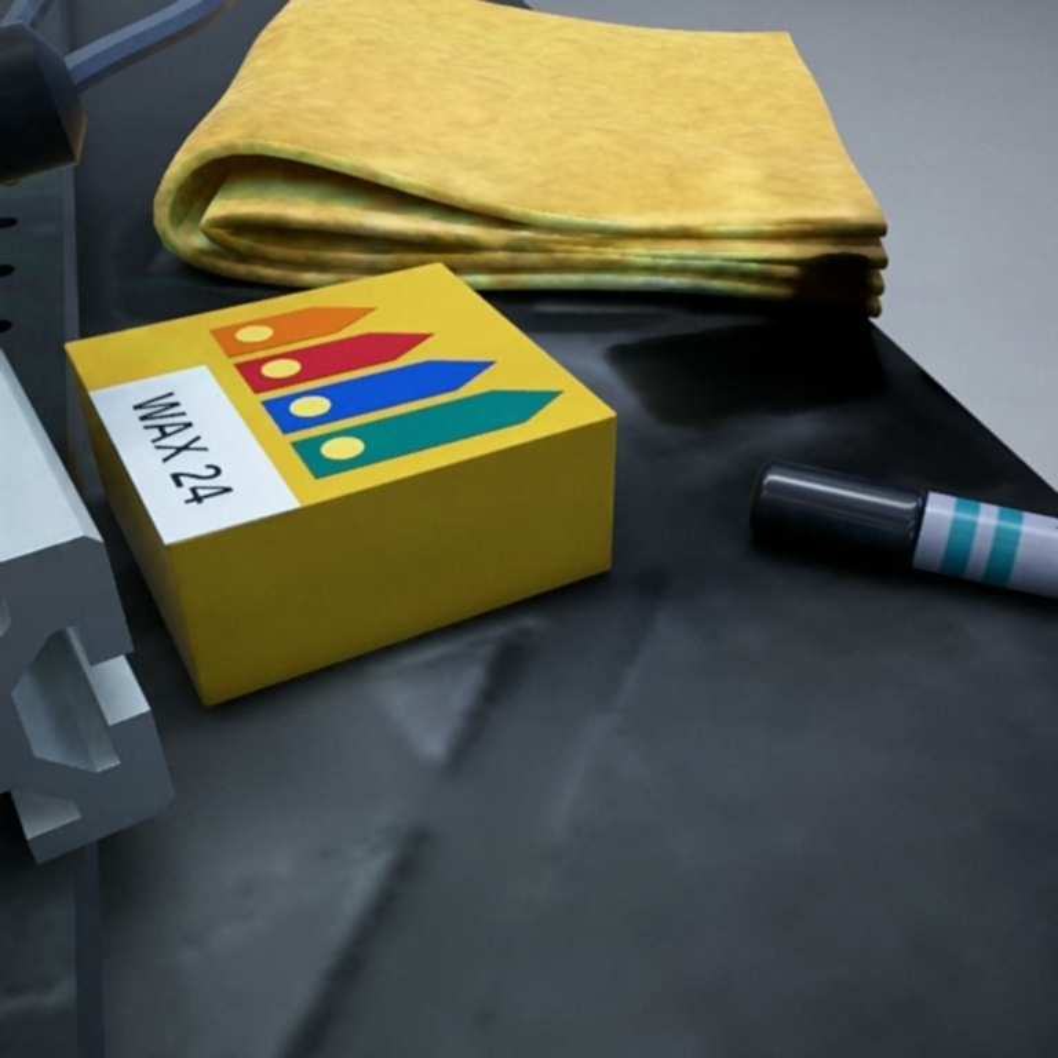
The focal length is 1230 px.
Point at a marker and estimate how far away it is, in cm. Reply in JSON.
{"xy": [791, 502], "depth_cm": 19.1}
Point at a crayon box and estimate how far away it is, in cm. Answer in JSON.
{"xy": [277, 419], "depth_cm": 17.5}
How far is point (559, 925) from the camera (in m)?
0.143
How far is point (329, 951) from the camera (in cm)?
14.0
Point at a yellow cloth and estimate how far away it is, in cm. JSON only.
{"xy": [334, 123], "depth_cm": 28.0}
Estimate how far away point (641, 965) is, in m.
0.139
